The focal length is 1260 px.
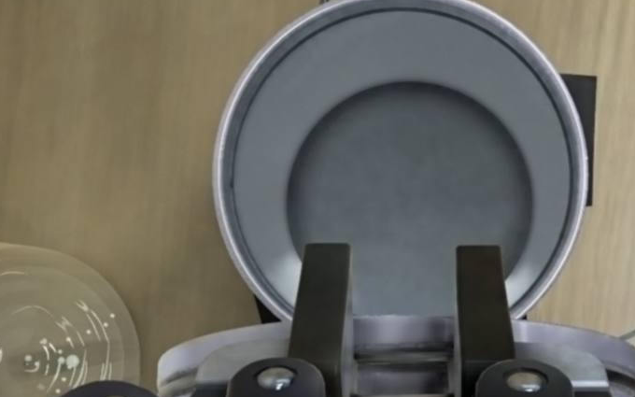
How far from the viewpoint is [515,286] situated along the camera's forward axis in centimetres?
38.2

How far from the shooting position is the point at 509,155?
0.445 metres

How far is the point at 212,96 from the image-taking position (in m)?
0.464

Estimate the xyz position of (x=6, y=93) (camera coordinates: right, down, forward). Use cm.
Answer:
(-11.4, -3.8, 47.3)

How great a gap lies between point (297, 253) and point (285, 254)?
39 mm

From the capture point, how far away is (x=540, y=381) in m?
0.151

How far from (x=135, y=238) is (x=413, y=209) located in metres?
0.102

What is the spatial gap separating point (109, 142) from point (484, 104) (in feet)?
0.449

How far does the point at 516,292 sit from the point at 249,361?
0.670ft

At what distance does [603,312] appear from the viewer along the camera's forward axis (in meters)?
0.443

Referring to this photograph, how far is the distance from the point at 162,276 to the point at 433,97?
0.118 m

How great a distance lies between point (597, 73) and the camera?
447mm

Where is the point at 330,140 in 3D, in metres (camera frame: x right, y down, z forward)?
(0.005, -0.021, 0.451)

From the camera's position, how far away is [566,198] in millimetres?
333

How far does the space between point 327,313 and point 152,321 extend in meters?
0.297

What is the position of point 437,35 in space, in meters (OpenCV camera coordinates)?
(0.034, -0.046, 0.354)

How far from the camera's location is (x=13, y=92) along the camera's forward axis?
1.551 feet

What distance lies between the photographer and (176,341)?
46.1 cm
